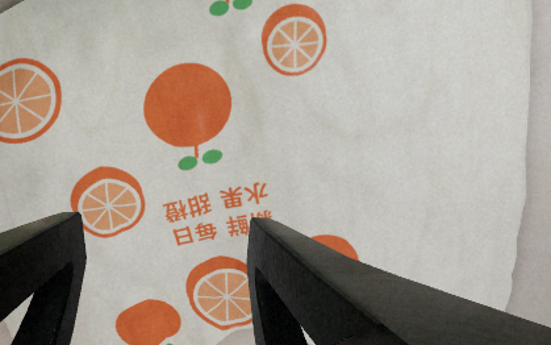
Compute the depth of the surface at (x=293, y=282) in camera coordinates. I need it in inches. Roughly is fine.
3 in
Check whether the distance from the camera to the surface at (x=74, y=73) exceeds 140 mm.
Yes
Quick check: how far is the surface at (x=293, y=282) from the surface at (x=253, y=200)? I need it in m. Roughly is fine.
0.19 m
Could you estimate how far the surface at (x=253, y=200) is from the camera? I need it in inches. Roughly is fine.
10 in
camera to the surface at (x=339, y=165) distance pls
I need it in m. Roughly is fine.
0.26 m
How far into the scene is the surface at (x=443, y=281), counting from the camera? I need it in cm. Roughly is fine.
30 cm
